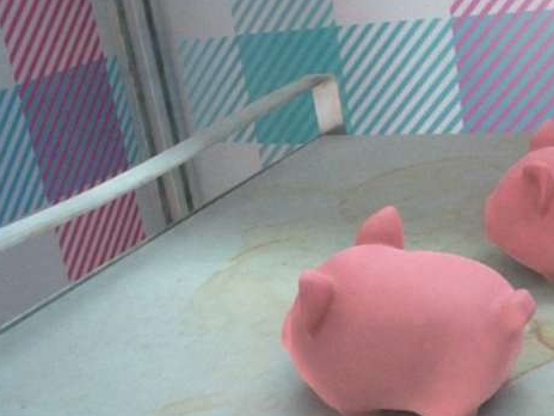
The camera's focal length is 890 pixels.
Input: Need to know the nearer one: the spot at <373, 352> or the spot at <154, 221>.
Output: spot at <373, 352>
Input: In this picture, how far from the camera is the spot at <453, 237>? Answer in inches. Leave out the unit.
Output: 9.1
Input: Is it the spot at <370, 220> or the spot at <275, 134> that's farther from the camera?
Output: spot at <275, 134>
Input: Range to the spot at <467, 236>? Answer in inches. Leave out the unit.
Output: 9.1
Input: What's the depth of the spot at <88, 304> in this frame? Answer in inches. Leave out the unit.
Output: 9.2
